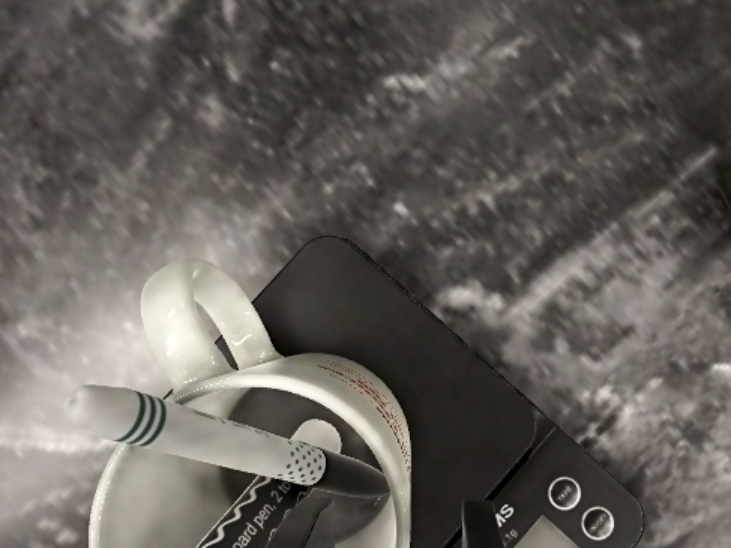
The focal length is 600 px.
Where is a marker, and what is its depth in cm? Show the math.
Position in the image: (212, 431)
Opposite edges: (189, 457), (200, 411)
Size in the image = sqrt((200 - 189)**2 + (457 - 411)**2) = 47 px
True size ~ 1.2 cm
Distance from the camera = focal length * true size / size in the image = 600 * 1.2 / 47 = 15.3 cm
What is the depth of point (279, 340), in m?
0.250
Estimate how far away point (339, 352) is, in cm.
25.0
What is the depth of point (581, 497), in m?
0.263
